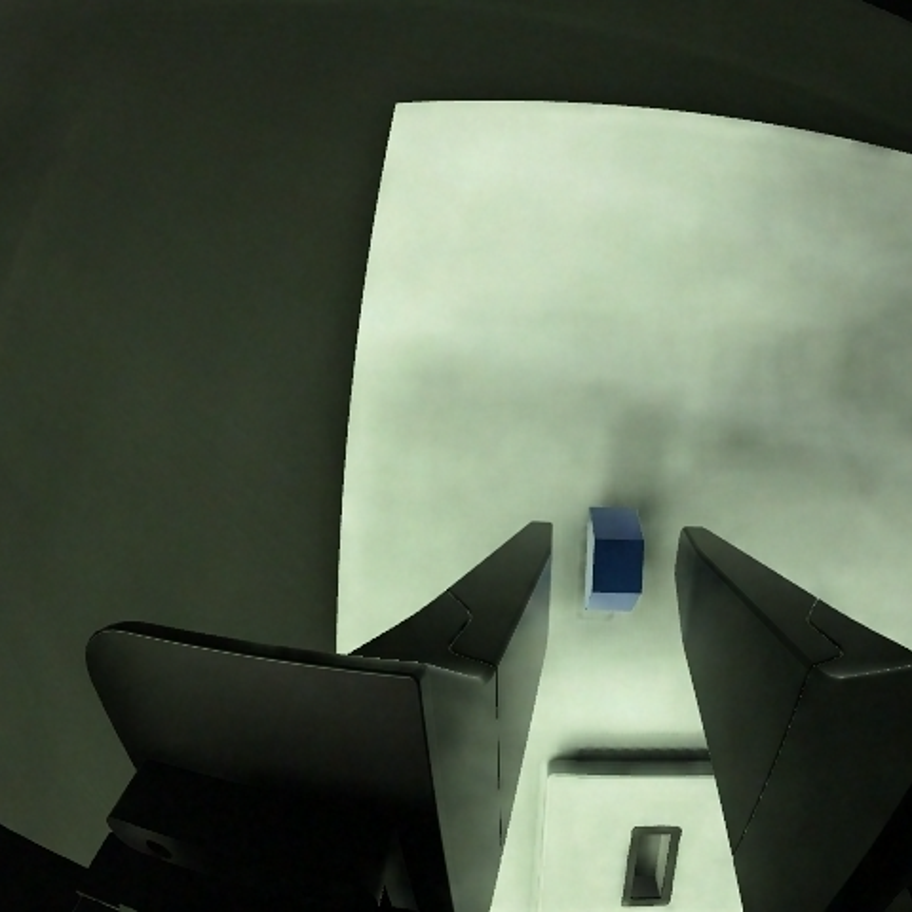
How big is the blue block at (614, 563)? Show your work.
Real size ≈ 2.0 cm
Edges: (612, 609), (617, 507)
Size in the image = sqrt((617 - 612)^2 + (609 - 507)^2) = 102 px
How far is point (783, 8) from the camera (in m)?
0.149
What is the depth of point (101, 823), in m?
0.134
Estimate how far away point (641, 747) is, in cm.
12.8
